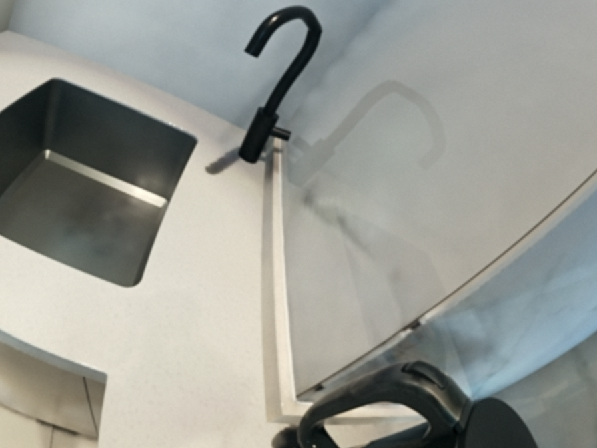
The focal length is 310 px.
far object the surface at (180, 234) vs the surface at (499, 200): the surface at (180, 234)
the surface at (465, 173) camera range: 21.4 centimeters
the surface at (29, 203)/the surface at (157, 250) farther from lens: the surface at (29, 203)
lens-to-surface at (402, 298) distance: 22.4 centimeters
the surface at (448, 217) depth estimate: 21.5 centimeters
